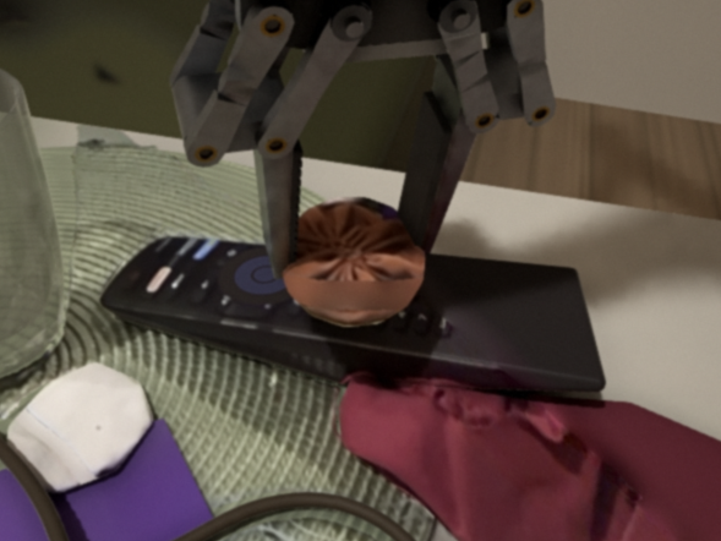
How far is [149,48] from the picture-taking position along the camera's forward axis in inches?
46.02

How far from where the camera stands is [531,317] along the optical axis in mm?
321

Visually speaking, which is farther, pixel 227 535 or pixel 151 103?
pixel 151 103

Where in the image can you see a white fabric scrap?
[58,421]

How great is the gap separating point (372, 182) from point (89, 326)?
18.7 centimetres

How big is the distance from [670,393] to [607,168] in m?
1.71

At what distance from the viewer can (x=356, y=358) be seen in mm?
315

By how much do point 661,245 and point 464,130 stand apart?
0.766ft

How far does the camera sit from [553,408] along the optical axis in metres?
0.31

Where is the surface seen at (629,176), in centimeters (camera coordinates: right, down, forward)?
(69.4, -24.1, 190.7)

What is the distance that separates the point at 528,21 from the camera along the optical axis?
7.90 inches

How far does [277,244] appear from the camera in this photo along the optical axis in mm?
256

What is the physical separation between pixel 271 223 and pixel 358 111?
82.3 cm

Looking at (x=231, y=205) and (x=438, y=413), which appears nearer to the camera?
(x=438, y=413)

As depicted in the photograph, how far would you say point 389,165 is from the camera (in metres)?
1.07

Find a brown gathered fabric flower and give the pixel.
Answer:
[345,288]

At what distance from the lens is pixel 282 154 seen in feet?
0.71

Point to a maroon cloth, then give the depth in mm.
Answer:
(509, 491), 272 mm

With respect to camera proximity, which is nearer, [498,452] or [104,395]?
[498,452]

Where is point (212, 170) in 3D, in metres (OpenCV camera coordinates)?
(-0.089, -0.060, 0.456)
